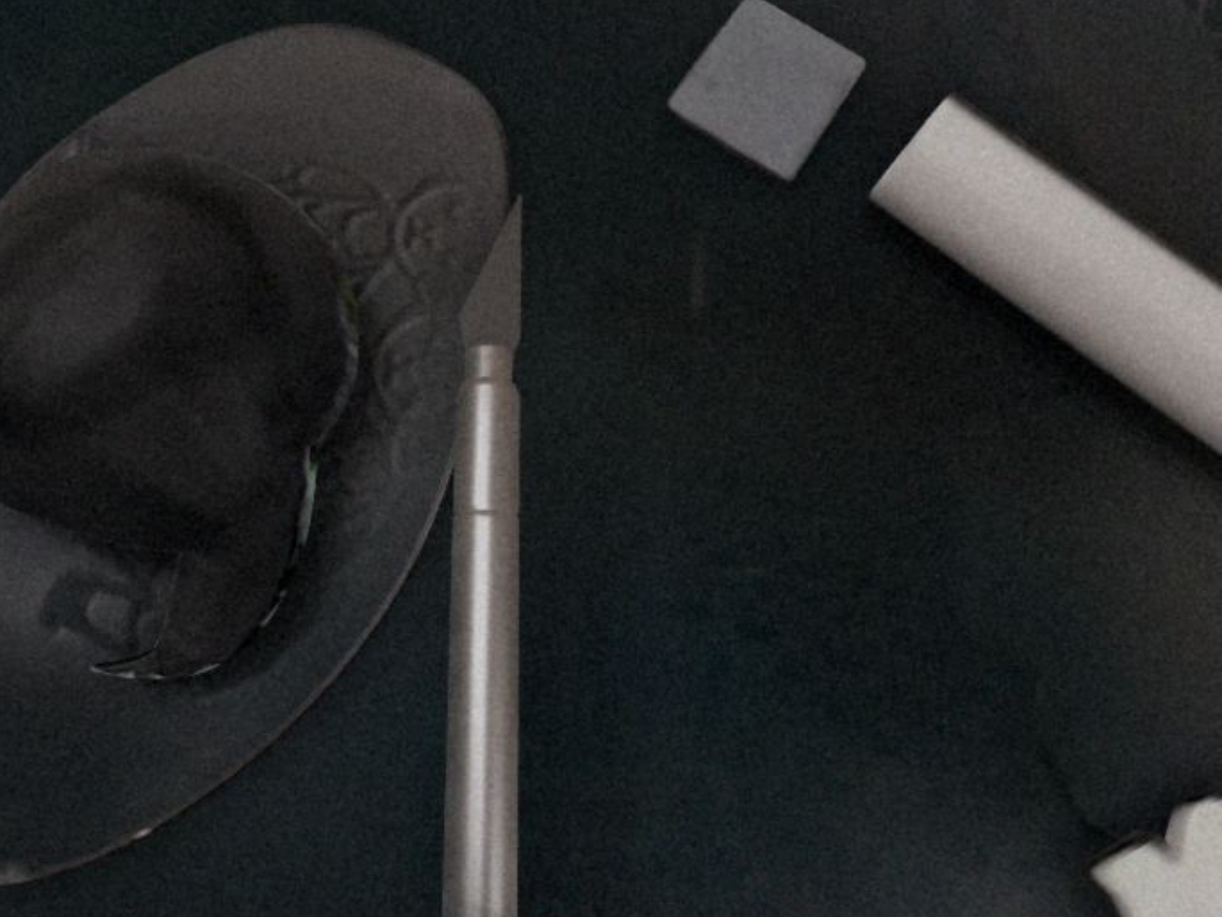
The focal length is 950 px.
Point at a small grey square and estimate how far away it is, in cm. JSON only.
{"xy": [791, 84], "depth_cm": 20.0}
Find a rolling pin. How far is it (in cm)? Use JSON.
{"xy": [1178, 305], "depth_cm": 16.7}
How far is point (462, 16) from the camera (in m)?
0.20
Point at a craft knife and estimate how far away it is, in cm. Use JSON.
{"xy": [487, 746], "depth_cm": 10.8}
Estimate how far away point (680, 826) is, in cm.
15.8
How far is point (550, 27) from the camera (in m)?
0.20
